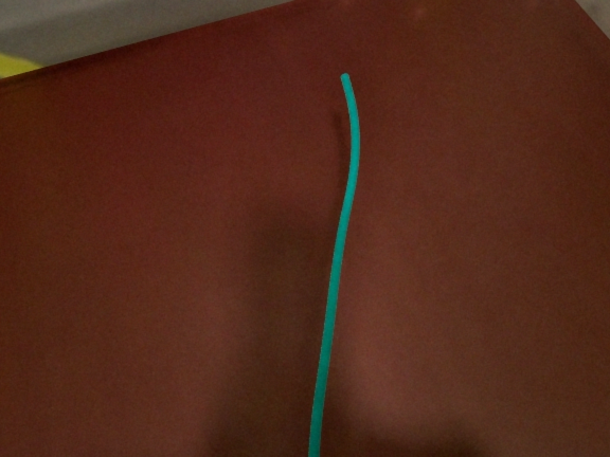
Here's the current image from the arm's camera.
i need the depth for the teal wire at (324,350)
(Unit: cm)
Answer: Roughly 11.5 centimetres
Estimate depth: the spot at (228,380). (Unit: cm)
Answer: Roughly 14.8 centimetres
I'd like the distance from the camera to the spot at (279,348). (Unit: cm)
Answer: Roughly 15.1 centimetres
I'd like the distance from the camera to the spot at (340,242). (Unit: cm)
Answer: Roughly 12.6 centimetres
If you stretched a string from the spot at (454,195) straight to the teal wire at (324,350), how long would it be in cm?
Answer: Roughly 8.4 centimetres
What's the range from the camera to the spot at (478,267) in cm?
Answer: Roughly 16.1 centimetres
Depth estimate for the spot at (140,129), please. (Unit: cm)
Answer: Roughly 18.9 centimetres
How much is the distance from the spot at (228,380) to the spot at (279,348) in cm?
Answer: Roughly 1.7 centimetres
